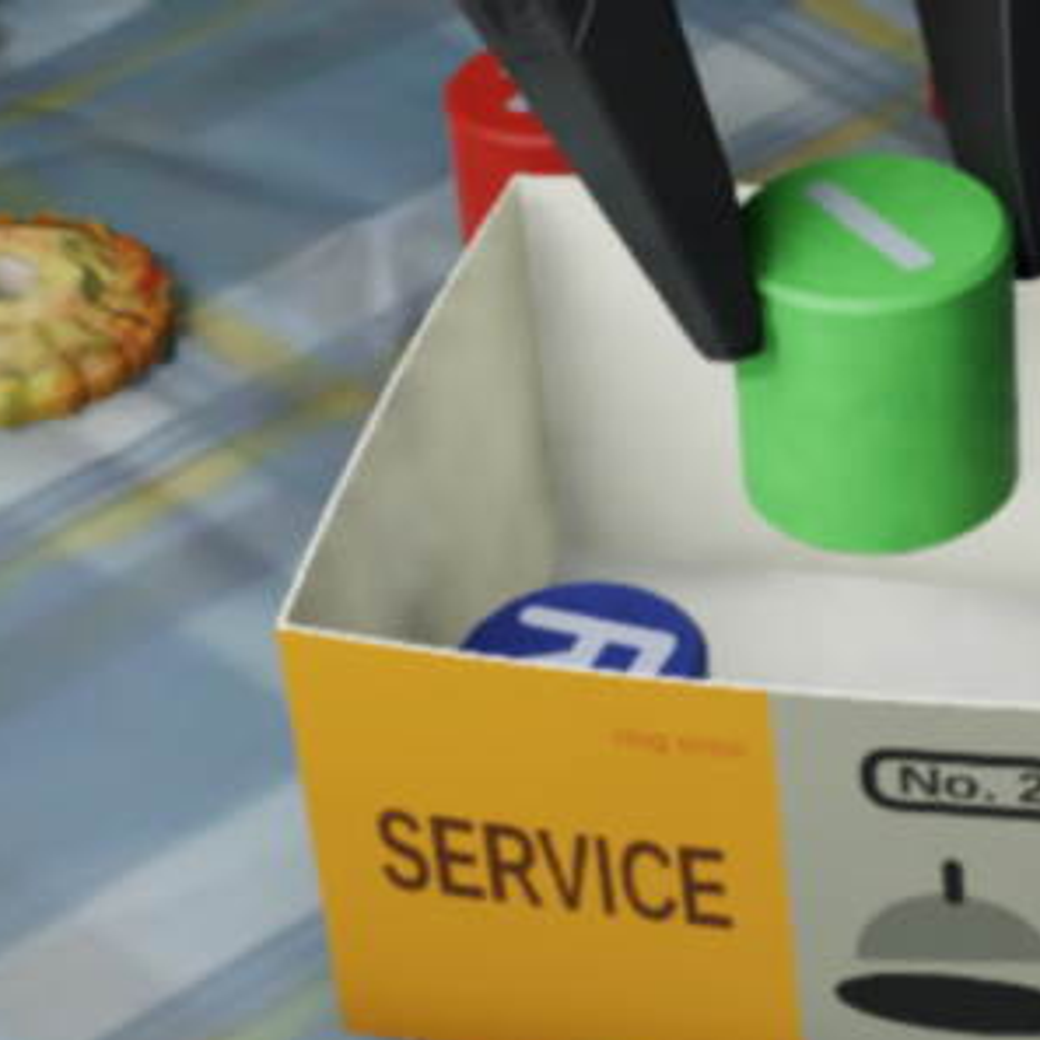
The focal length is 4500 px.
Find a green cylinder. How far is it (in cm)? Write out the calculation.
Position in the image: (926, 246)
Endpoints: (877, 154), (877, 556)
Span in pixels = 556 - 154 = 402 px
True span ~ 4.0 cm
Distance = focal length * true span / span in pixels = 4500 * 4.0 / 402 = 44.8 cm
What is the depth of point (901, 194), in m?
0.439
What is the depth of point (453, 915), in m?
0.474
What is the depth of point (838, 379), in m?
0.430
